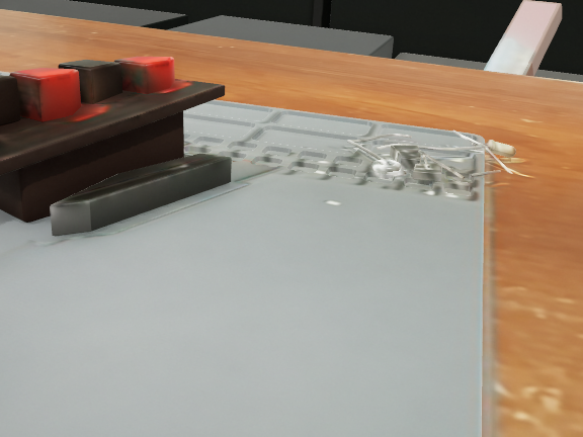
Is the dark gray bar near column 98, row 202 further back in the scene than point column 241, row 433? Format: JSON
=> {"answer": true}
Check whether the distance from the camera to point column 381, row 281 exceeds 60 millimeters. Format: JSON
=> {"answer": true}
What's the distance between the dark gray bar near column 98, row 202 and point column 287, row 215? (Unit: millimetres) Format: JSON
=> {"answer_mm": 41}
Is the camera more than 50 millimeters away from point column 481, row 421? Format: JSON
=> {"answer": true}
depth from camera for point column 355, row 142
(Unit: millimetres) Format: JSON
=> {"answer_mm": 211}
